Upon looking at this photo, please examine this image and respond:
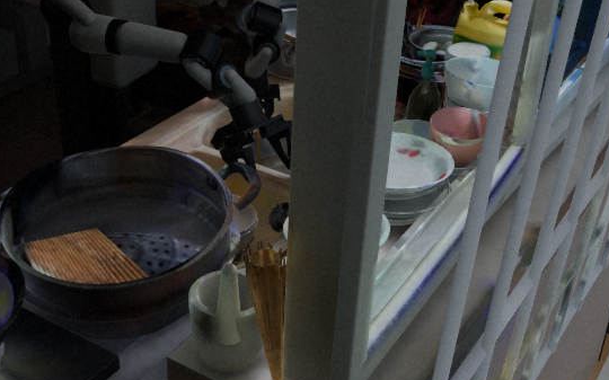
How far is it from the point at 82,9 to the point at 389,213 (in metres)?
0.651

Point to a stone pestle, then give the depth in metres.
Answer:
(227, 317), 1.171 metres

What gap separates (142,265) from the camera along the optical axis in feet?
4.640

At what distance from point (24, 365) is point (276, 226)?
540 mm

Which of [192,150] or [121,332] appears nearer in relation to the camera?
[121,332]

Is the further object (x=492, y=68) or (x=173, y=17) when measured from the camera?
(x=173, y=17)

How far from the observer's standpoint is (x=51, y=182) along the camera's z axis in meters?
1.491

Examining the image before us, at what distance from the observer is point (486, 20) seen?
1859 mm

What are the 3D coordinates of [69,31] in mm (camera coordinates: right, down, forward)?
(-423, -286, 1628)

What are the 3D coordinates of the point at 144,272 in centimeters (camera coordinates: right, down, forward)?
(-24.5, 12.7, 140.3)

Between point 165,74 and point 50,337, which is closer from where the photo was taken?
point 50,337

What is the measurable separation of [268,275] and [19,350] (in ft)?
1.312

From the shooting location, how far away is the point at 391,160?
1.620m

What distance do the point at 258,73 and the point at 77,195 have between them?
0.526 m

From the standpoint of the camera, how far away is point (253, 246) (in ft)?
6.030

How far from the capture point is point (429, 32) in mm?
2169

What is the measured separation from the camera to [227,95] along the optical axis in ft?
5.249

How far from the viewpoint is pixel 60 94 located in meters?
2.246
